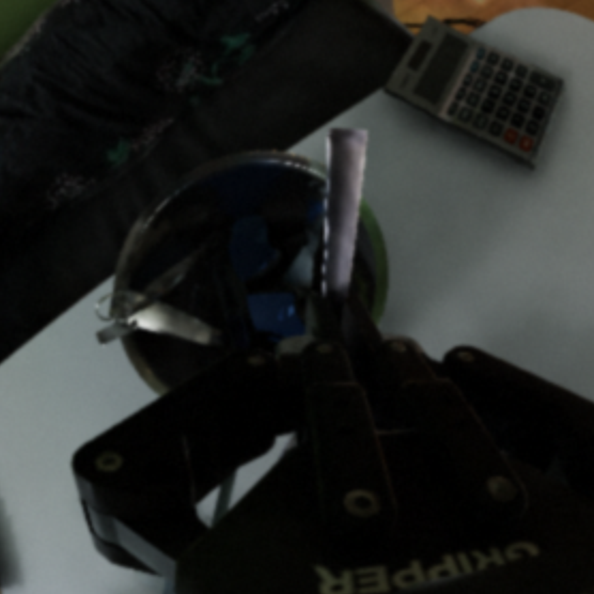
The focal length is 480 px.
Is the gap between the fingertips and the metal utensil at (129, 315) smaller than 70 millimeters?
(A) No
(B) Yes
(A)
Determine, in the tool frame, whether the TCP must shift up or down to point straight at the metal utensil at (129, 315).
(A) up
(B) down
(B)
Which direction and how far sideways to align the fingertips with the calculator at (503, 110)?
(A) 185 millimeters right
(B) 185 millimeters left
(A)
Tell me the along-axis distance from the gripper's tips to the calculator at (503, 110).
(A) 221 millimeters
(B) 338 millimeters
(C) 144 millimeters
(A)
